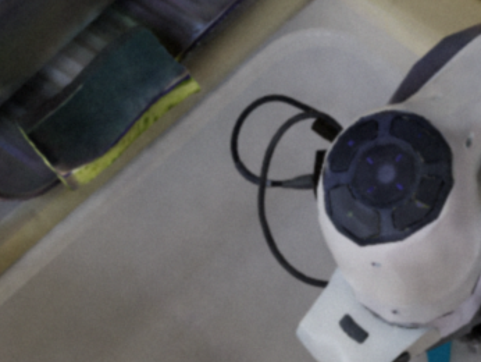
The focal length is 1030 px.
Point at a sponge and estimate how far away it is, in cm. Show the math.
Pixel: (145, 71)
Edges: (43, 158), (169, 55)
Span in pixels = √((169 − 43)² + (158 − 55)²) = 163 px
Actual span ≈ 11.3 cm
Distance from the camera = focal length × actual span ÷ span in pixels = 1030 × 11.3 ÷ 163 = 71.4 cm
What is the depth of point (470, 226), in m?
0.547
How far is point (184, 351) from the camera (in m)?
0.900
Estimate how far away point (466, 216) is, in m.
0.536
